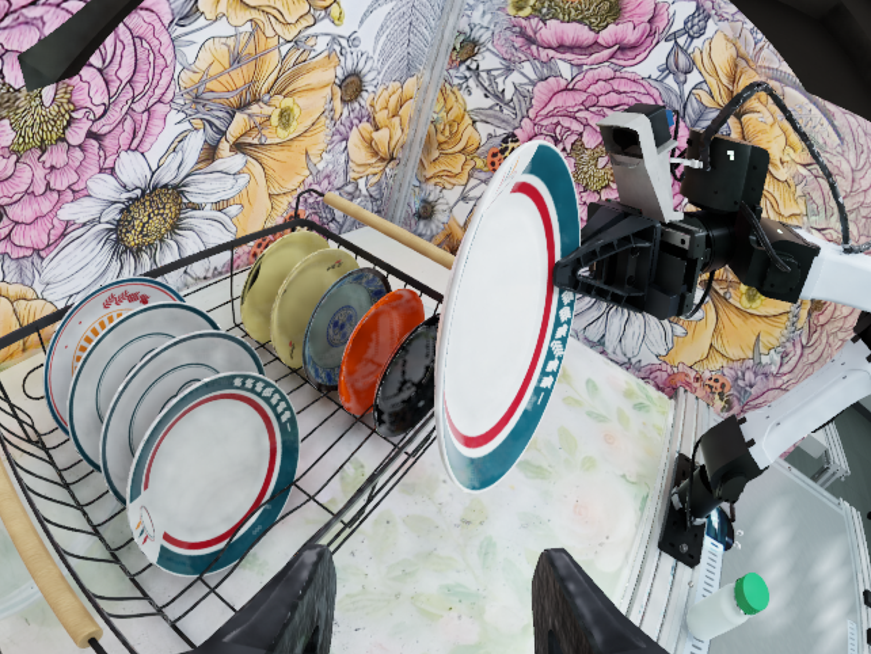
Looking down from my wrist, is the white plate at pixel [495, 284] off to my left? no
Closer to the jaws, pixel [234, 493] or is it pixel [220, 379]? Answer in a sentence. My pick is pixel [220, 379].
how far ahead of the gripper tips is the white plate at pixel [495, 284] along its axis
Answer in a sentence. The white plate at pixel [495, 284] is 0.133 m ahead.
